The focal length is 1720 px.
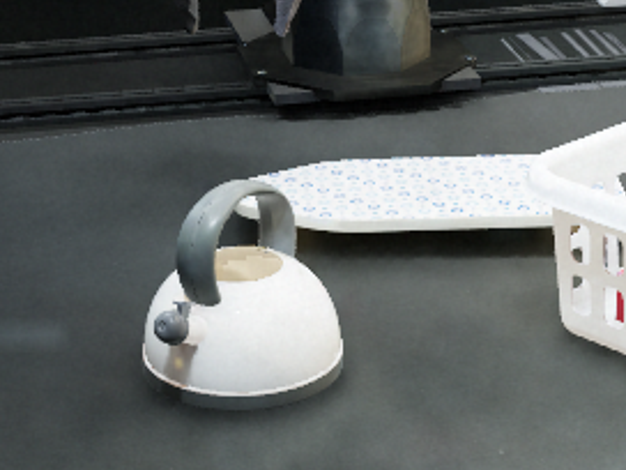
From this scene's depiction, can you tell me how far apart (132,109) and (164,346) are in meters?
0.522

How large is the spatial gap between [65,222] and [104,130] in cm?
20.6

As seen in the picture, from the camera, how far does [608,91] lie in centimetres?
155.9

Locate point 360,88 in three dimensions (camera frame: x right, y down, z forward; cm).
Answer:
(4.0, -12.5, 148.5)

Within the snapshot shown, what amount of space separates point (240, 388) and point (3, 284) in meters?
0.254

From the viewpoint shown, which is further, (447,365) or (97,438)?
(447,365)

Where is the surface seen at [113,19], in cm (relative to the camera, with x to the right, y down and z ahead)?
(-19.8, -21.3, 171.1)

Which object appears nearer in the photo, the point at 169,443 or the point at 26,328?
the point at 169,443

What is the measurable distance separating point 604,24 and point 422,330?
0.728 m

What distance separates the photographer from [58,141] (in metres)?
1.456

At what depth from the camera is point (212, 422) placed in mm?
1006

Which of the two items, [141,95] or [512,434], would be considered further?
[141,95]

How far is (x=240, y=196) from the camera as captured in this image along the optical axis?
1.012m

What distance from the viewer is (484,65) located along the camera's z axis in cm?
157.1

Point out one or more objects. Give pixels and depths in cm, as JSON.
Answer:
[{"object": "white dome-shaped container", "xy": [249, 346], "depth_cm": 100.8}]

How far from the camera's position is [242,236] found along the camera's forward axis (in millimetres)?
1263

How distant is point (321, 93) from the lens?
1487mm

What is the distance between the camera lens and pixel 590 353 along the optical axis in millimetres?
1084
